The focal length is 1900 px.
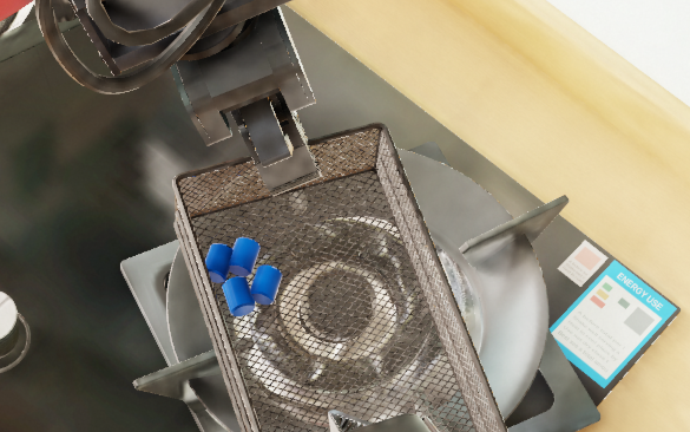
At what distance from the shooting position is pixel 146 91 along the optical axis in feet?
4.329

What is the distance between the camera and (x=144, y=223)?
127.0 cm

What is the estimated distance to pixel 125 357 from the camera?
1223 millimetres

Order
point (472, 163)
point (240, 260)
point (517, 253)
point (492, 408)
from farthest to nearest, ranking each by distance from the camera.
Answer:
1. point (472, 163)
2. point (517, 253)
3. point (240, 260)
4. point (492, 408)

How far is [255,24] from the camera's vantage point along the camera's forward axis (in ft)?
2.715

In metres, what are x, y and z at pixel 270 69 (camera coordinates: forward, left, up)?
(0.823, 0.032, 0.064)

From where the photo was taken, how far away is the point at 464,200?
1244 mm

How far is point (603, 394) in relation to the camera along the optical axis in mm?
1228

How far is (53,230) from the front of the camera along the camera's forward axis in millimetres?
1264

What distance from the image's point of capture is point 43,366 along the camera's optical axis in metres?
1.217

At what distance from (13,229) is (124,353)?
0.118 metres

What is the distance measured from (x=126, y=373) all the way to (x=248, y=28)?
44.5 cm

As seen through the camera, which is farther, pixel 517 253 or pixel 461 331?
pixel 517 253

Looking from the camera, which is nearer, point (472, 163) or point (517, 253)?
point (517, 253)

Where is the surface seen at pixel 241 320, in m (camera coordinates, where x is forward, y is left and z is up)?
(0.972, 0.053, -0.053)

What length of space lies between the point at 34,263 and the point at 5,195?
56 mm

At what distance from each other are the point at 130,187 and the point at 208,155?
5.8 centimetres

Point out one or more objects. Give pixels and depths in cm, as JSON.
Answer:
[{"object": "blue peg", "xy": [244, 246], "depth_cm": 97.6}, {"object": "stove fixture", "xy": [519, 326], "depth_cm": 120.2}]
